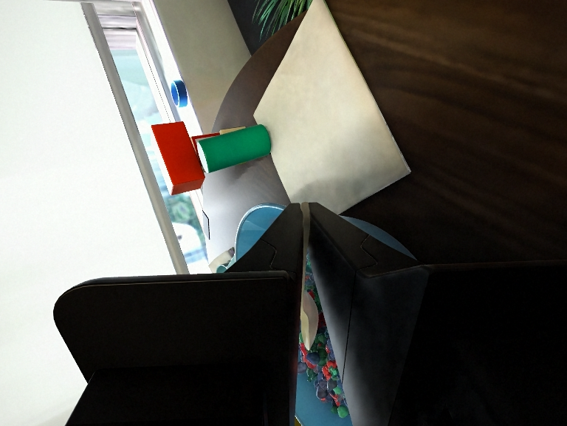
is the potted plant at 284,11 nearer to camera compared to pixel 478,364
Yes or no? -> no
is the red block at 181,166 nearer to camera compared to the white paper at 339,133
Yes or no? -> no
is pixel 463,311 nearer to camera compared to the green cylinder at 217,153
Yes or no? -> yes
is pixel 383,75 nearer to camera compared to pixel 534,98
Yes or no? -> no
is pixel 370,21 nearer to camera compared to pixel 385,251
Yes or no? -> no
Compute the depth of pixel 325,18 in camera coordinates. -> Along the camera's viewing axis, pixel 325,18 is 17.9 cm out.
